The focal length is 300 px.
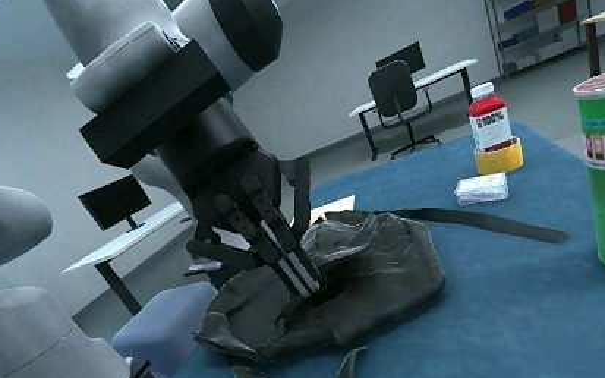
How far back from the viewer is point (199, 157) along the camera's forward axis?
0.736ft

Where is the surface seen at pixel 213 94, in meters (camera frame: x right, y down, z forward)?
(-0.058, -0.059, 0.204)

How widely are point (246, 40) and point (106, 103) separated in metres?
0.17

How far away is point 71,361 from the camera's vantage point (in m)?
0.45

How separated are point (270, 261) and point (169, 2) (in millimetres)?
413

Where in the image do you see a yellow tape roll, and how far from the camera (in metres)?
(510, 158), 0.651 metres

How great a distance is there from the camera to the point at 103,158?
0.19m

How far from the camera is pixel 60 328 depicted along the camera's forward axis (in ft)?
1.50

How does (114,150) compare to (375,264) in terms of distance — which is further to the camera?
(375,264)

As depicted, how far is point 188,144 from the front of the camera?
22.6 centimetres

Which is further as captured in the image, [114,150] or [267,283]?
[267,283]

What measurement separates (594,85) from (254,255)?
35.6cm

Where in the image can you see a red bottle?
(488, 136)

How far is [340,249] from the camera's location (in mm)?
478

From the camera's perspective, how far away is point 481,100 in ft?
2.13

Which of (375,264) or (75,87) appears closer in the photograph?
(75,87)

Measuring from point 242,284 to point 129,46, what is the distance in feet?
1.80

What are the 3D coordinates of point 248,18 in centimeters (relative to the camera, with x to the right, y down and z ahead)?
(-5.3, -16.1, 31.2)

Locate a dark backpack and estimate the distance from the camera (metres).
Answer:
[394,271], 0.438 metres

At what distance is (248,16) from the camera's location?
311 mm
